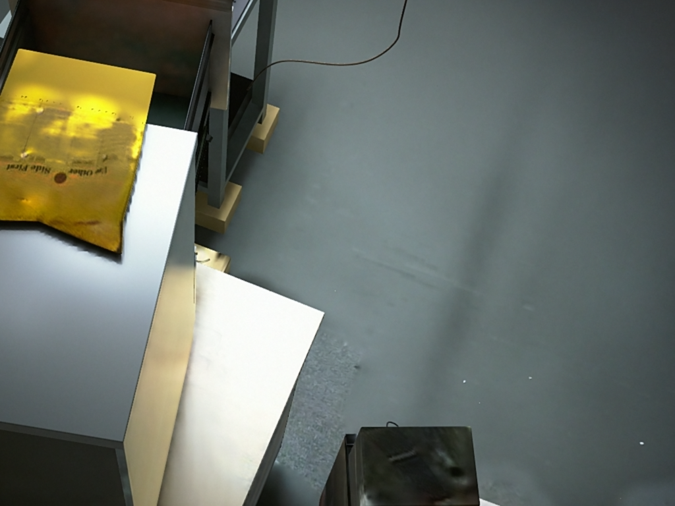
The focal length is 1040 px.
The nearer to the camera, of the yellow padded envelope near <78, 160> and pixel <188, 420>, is the yellow padded envelope near <78, 160>.
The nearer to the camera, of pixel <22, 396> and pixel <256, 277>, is pixel <22, 396>.
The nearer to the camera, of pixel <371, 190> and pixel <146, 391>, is pixel <146, 391>.
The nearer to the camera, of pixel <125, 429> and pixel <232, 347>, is pixel <125, 429>.
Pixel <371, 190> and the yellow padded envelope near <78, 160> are 1.99 m apart.
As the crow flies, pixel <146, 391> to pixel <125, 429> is 0.15 m.
